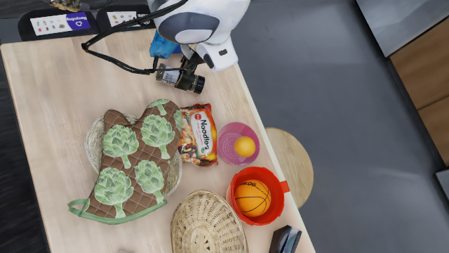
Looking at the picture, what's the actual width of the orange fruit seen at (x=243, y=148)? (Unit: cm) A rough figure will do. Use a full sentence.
Edge to edge, the orange fruit seen at (x=243, y=148) spans 6 cm.

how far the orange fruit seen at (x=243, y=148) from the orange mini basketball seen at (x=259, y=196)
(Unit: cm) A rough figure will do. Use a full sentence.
The Euclidean distance from the orange fruit seen at (x=243, y=148) to the orange mini basketball seen at (x=259, y=196) measures 13 cm.

